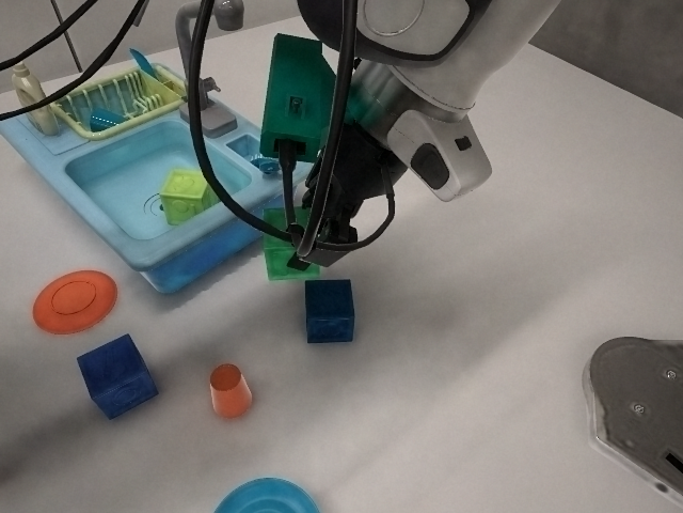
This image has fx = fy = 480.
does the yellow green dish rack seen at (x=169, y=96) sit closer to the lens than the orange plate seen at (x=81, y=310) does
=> No.
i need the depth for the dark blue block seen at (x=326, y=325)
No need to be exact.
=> About 21 inches.
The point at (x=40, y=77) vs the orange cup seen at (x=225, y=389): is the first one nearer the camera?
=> No.
